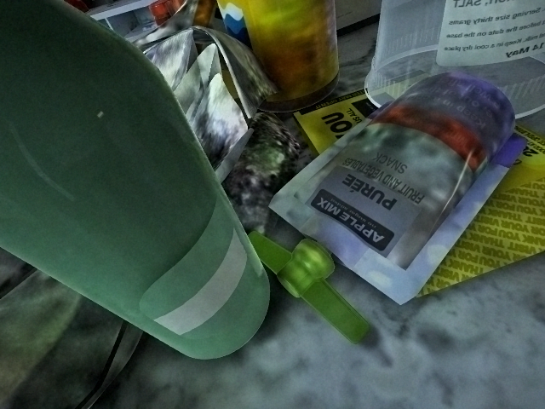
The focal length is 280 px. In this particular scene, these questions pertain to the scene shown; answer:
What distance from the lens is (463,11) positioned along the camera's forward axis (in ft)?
0.420

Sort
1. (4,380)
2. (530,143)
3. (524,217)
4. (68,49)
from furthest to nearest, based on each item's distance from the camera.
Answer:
(530,143), (524,217), (4,380), (68,49)

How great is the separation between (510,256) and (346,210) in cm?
6.3

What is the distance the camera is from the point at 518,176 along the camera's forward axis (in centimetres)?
12.8

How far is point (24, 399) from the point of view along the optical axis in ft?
0.297

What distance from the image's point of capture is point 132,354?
0.119 meters

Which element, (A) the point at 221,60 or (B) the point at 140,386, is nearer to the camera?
(B) the point at 140,386

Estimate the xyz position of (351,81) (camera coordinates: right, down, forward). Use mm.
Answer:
(66, -103, 230)

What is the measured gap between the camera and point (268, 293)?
0.373 feet

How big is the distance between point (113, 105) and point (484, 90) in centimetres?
15.3

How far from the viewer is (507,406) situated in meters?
0.081

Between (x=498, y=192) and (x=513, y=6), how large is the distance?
8.2 cm

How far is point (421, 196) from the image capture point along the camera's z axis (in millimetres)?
114

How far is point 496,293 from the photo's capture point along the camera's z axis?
0.101 metres

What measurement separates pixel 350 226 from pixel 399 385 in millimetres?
58

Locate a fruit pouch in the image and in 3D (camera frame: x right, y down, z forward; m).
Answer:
(421, 164), at (0.064, -0.017, 0.119)

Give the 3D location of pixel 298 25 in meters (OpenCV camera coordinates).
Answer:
(0.016, -0.112, 0.173)

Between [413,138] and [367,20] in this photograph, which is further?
[367,20]
